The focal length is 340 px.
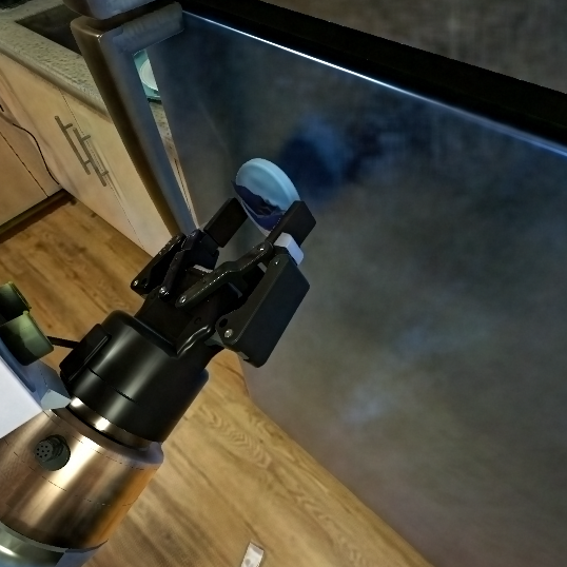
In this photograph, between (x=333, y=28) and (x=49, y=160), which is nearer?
(x=333, y=28)

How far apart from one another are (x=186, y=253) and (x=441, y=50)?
0.181 m

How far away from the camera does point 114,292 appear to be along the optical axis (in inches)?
57.75

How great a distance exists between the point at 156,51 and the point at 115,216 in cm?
130.0

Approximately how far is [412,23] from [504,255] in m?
0.118

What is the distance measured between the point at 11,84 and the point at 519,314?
5.137 feet

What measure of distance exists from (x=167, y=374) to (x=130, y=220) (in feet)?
4.186

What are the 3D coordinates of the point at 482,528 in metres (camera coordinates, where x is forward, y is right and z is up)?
(0.480, 0.272, -0.338)

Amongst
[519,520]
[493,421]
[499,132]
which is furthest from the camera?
[519,520]

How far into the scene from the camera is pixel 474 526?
494 millimetres

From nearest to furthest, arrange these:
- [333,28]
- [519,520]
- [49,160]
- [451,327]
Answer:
[333,28] < [451,327] < [519,520] < [49,160]

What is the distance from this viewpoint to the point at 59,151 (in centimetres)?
129.0

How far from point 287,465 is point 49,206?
170.9 cm

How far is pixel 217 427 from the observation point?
3.856 ft

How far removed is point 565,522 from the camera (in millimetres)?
323

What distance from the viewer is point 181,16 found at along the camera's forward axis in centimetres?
21.9

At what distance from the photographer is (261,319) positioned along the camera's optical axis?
6.95 inches

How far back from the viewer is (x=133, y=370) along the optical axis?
6.94 inches

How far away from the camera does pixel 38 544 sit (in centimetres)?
15.0

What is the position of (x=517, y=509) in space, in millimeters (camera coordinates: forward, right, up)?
(369, 246, -239)

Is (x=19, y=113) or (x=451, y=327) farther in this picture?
(x=19, y=113)

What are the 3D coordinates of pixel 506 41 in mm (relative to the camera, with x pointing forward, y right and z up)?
(128, 80, 87)

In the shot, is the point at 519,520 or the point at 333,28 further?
the point at 519,520
